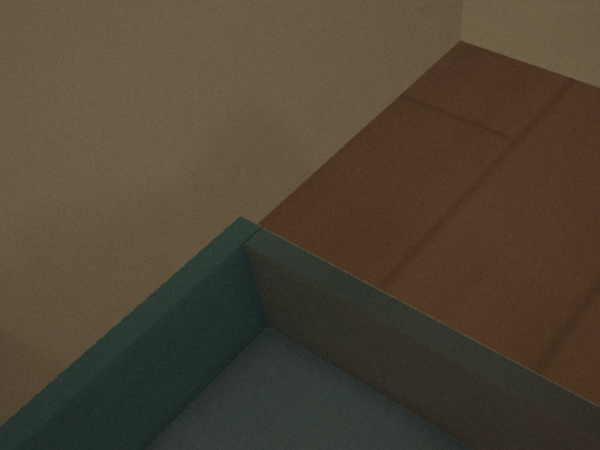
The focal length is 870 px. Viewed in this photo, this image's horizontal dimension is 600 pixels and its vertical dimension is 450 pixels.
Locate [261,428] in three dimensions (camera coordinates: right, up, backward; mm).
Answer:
(-12, -64, -275)

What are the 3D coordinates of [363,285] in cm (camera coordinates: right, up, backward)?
(1.9, -1.8, -25.5)

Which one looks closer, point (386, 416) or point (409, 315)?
point (409, 315)

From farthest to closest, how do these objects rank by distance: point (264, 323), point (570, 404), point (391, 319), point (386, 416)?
point (264, 323) > point (386, 416) > point (391, 319) > point (570, 404)

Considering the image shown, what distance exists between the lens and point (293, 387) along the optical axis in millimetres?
285

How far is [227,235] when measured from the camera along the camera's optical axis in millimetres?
273

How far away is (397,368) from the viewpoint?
10.23 inches

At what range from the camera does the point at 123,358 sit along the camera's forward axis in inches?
9.65

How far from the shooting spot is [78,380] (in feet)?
0.781

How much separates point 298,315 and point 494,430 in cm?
7.2

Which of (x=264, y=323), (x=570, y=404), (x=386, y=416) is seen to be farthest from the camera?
(x=264, y=323)

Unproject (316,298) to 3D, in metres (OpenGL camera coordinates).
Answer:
(0.005, -0.022, -0.262)

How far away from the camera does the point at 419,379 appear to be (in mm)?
255

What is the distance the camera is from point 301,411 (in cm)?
27.8

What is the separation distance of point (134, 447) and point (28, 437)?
48mm

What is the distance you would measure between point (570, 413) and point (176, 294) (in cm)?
11.5

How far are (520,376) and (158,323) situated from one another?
0.335 ft

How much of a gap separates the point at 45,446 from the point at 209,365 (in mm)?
65

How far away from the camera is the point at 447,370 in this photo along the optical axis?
240mm

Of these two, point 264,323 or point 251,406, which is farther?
point 264,323

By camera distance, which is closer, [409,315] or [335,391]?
[409,315]

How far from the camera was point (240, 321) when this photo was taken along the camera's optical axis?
0.946 feet
